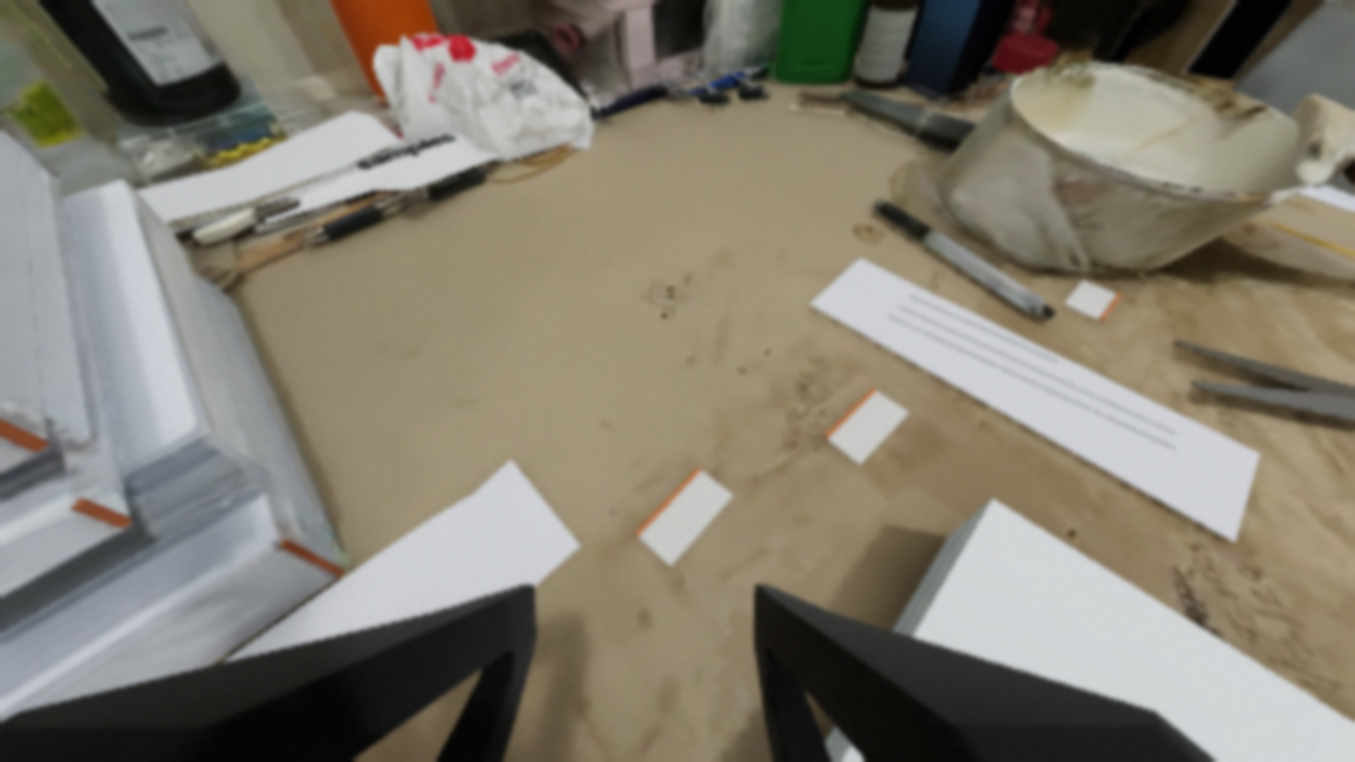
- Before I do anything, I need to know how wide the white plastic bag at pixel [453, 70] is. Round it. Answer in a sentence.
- It measures about 7 centimeters.
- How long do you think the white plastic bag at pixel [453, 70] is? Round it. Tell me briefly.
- Maybe 17 centimeters.
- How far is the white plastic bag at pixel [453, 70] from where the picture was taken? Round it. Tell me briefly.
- 37 centimeters or so.
